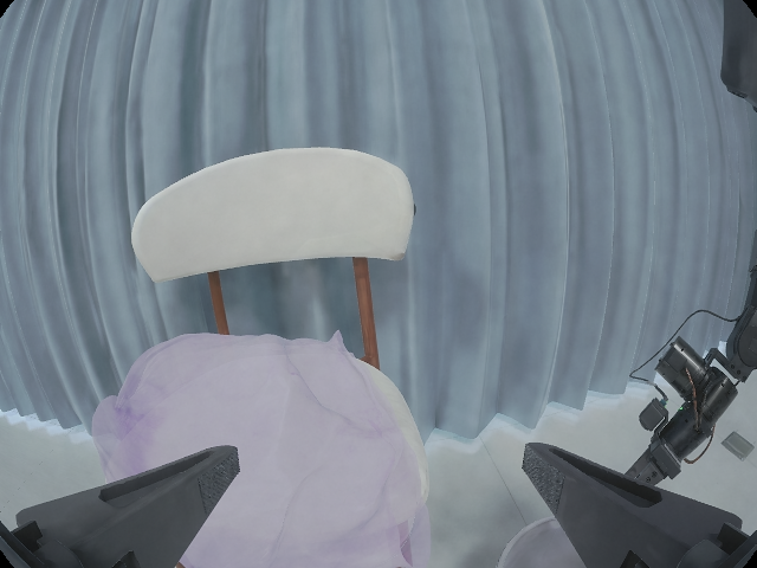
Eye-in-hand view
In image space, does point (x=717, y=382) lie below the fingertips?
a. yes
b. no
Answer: b. no
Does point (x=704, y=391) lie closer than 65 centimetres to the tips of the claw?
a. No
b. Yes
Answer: b. Yes
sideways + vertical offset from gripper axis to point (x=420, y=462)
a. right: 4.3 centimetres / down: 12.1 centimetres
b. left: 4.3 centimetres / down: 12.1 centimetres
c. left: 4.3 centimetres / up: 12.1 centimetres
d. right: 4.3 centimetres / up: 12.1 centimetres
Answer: a. right: 4.3 centimetres / down: 12.1 centimetres
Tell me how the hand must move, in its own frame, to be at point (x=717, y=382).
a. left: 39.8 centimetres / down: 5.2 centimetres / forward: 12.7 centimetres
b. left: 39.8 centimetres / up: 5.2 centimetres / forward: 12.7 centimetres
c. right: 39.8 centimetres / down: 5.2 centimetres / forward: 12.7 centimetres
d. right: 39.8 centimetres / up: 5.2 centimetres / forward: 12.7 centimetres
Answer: c. right: 39.8 centimetres / down: 5.2 centimetres / forward: 12.7 centimetres
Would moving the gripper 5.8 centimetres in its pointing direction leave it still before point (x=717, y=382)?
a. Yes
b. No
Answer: a. Yes
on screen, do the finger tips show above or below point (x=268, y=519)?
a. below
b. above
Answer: b. above
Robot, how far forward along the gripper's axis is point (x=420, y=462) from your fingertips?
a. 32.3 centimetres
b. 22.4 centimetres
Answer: b. 22.4 centimetres
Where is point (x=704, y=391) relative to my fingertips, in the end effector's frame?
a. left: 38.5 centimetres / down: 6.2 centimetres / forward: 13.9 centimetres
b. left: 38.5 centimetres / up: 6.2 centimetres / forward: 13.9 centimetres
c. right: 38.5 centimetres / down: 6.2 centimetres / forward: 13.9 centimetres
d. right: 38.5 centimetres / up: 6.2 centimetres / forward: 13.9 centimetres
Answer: c. right: 38.5 centimetres / down: 6.2 centimetres / forward: 13.9 centimetres
